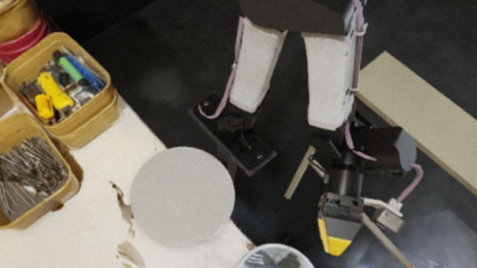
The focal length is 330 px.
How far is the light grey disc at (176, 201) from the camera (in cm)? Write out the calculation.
Real size ~ 21.0 cm
Opposite edges: (145, 233), (218, 160)
Apparent size = sqrt((218 - 145)**2 + (233 - 160)**2) = 103 px
Depth = focal length * real size / apparent size = 330 * 21.0 / 103 = 67.3 cm
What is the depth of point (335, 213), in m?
0.539
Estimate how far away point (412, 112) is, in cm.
114.4
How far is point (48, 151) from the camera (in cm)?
68.6
